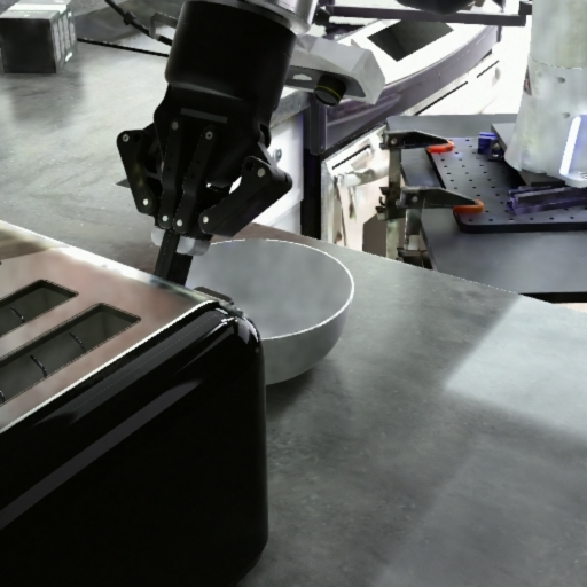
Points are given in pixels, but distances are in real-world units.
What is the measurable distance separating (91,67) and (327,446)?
1.044 metres

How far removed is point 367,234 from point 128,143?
1132 millimetres

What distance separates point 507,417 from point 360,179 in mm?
889

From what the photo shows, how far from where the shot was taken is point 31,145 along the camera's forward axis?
49.66 inches

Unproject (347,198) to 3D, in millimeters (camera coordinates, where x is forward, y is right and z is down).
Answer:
(1623, 92, -160)

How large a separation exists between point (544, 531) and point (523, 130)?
0.727 metres

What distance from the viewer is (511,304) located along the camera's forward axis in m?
0.891

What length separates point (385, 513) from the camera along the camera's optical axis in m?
0.651

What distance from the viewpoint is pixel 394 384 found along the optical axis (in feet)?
2.564

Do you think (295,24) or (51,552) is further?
(295,24)

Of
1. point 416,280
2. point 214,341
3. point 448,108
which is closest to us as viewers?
point 214,341

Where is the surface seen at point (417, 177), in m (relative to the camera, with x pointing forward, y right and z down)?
(1.348, 0.175, -0.164)

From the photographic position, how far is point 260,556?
2.004ft

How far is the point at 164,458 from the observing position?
486 mm

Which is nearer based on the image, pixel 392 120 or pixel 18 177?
pixel 18 177

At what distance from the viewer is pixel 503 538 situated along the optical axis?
0.629m

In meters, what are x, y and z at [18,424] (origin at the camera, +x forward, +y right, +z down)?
(0.436, -0.125, 0.060)

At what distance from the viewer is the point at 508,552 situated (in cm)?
61.9

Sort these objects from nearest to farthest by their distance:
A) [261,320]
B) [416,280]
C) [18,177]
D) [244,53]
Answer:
[244,53] → [261,320] → [416,280] → [18,177]

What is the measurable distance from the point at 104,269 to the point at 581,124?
0.810m

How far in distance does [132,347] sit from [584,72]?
86.5cm

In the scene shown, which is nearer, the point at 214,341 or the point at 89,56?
the point at 214,341

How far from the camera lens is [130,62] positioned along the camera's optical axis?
5.208 feet
